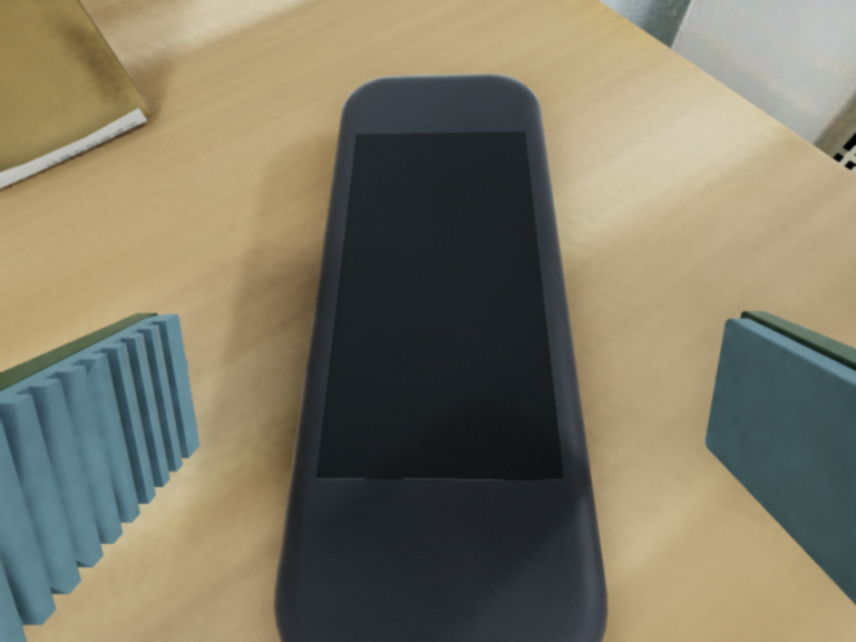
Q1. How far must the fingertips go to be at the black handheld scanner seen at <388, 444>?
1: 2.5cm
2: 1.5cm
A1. 1

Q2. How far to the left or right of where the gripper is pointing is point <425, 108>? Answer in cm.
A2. Left by 0.6cm

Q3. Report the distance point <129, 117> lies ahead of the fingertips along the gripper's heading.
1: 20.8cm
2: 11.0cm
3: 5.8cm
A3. 2

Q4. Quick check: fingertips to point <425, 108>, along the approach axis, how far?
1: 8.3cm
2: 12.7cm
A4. 1

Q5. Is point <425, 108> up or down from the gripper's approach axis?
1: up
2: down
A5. 1

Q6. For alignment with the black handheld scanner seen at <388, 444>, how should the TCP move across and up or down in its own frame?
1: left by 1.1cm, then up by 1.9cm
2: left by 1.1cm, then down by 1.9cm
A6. 2

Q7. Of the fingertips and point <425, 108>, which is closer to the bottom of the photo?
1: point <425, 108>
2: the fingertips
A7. 2

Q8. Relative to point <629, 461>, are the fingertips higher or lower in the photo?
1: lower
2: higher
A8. 2

